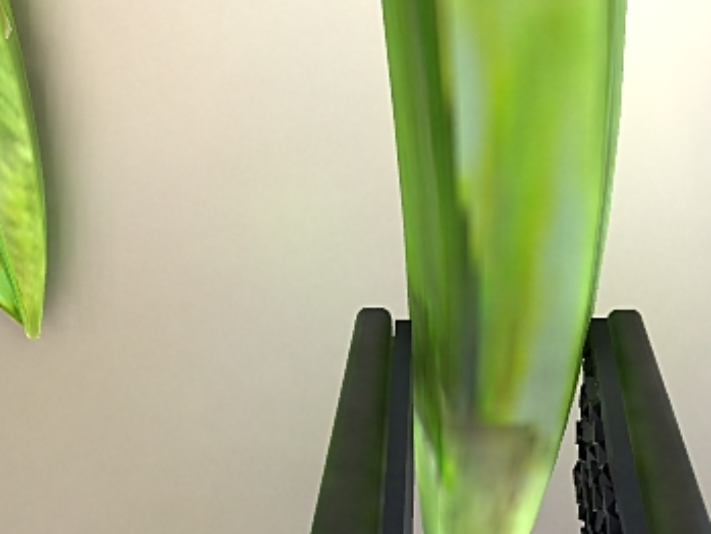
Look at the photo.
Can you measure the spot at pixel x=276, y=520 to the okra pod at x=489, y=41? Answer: Between the spot at pixel x=276, y=520 and the okra pod at x=489, y=41, the distance is 15.9 inches.
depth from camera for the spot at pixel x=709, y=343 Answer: Relative to the camera, the spot at pixel x=709, y=343 sits at a depth of 15.7 inches.
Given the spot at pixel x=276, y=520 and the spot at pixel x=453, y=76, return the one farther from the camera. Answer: Comparing the spot at pixel x=276, y=520 with the spot at pixel x=453, y=76, the object at greater depth is the spot at pixel x=276, y=520.
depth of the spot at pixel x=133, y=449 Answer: The spot at pixel x=133, y=449 is at a depth of 19.6 inches.
